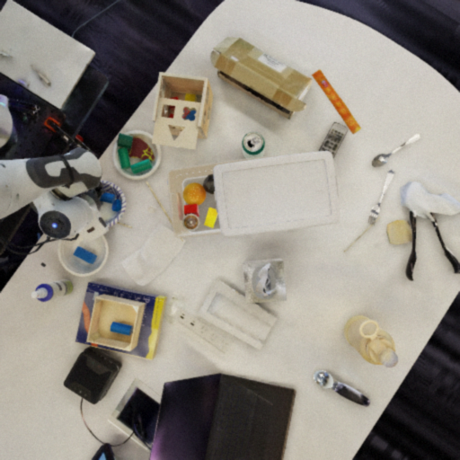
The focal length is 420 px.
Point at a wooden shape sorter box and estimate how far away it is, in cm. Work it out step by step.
Pixel: (177, 85)
Opposite edges: (177, 147), (187, 75)
Size in the image = sqrt((187 - 177)**2 + (147 - 75)**2) = 73 px
Physical size ~ 19.9 cm
Depth = focal length * physical size / size in the image = 420 * 19.9 / 73 = 114.5 cm
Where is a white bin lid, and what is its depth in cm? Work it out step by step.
Pixel: (238, 184)
Opposite edges: (215, 201), (337, 186)
Size in the image = sqrt((337 - 215)**2 + (201 - 186)**2) = 123 px
Physical size ~ 33.8 cm
Depth = focal length * physical size / size in the image = 420 * 33.8 / 123 = 115.4 cm
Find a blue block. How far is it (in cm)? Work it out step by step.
Pixel: (88, 258)
Opposite edges: (75, 250), (95, 260)
Size in the image = sqrt((95 - 75)**2 + (260 - 250)**2) = 22 px
Physical size ~ 6.5 cm
Depth = focal length * physical size / size in the image = 420 * 6.5 / 22 = 124.1 cm
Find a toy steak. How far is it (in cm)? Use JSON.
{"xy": [137, 145], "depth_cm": 129.5}
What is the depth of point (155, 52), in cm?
208.2
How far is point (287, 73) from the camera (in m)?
1.21
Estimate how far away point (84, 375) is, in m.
1.23
